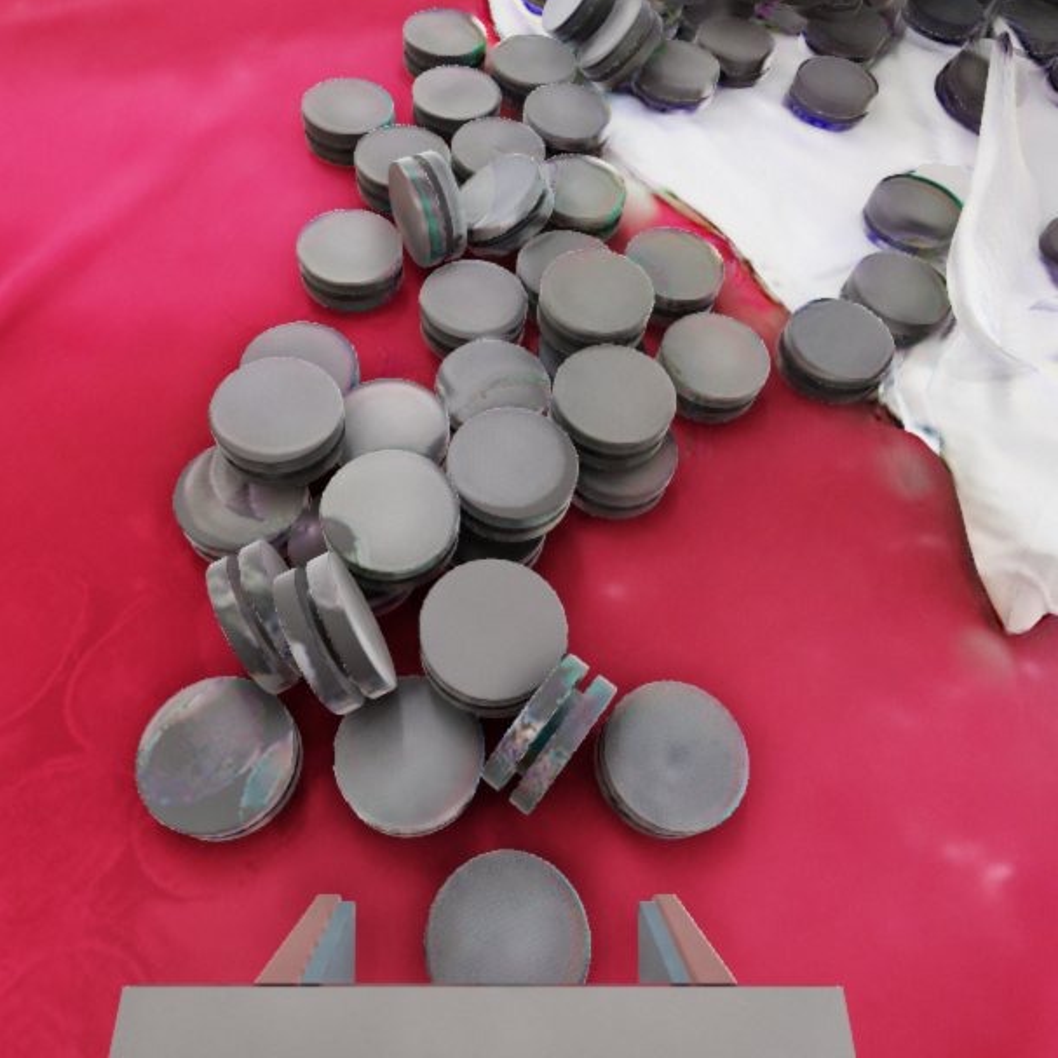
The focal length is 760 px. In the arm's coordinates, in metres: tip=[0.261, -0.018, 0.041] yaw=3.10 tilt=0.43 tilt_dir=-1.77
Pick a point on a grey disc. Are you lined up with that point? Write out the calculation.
Grey disc: pixel (497, 635)
Where the gripper would land: (493, 945)
Gap right in the image ≈ 0.000 m
Gap up in the image ≈ 0.059 m
Image right, in the arm's axes = (cos(yaw), sin(yaw)) = (cos(3.10), sin(3.10)) = (-0.999, 0.042)
Image up, in the arm's axes = (-sin(yaw), cos(yaw)) = (-0.042, -0.999)
Move = gap right × image right + gap up × image up = 0.000 × (-0.999, 0.042) + 0.059 × (-0.042, -0.999) = (-0.002, -0.059) m
Target = tip + move = (0.261, -0.018) + (-0.002, -0.059) = (0.259, -0.077) m
Distance to move = √((-0.002)² + (-0.059)²) = 0.059 m
Lined up (within 0.02 m)? 0.059 ≥ 0.02, so no
